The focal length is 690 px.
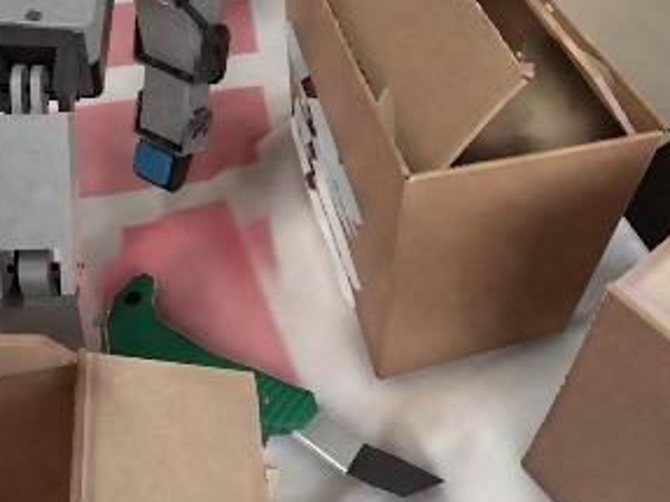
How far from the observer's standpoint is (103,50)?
10.41 inches

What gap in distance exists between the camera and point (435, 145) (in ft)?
0.799

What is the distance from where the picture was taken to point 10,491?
10.17 inches

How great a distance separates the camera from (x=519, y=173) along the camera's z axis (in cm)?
25.2

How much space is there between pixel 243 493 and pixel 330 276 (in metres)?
0.200

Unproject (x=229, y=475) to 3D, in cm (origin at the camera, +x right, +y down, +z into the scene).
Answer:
(-2.9, 6.3, 20.5)

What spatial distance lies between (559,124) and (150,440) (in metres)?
0.188

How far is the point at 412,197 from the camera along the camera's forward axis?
0.245 m

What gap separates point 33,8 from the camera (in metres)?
0.234

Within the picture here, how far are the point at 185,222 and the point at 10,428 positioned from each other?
205 mm

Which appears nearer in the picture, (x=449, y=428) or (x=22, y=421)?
(x=22, y=421)

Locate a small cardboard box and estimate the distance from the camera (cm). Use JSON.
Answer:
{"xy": [510, 192], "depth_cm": 25.9}

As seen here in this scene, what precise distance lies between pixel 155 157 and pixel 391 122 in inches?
5.88

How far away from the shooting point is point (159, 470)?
19.4cm

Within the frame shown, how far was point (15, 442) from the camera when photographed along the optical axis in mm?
231

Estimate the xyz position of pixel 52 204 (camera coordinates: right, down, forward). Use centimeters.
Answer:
(-9.3, -1.6, 23.1)
